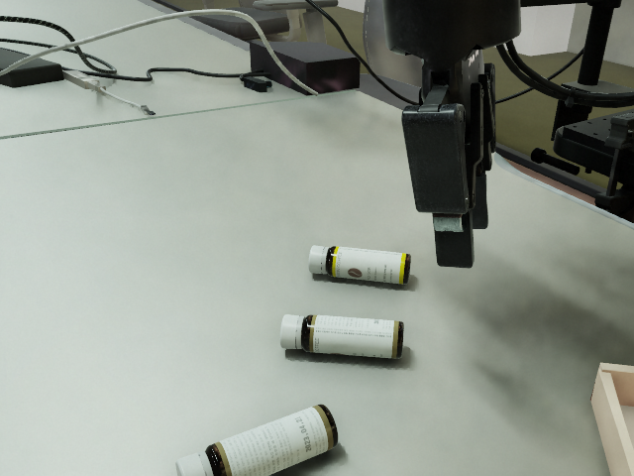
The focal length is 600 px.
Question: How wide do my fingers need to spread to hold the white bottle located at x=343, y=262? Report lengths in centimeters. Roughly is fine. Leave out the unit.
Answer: 2

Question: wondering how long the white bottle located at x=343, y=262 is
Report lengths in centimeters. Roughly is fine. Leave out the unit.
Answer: 7

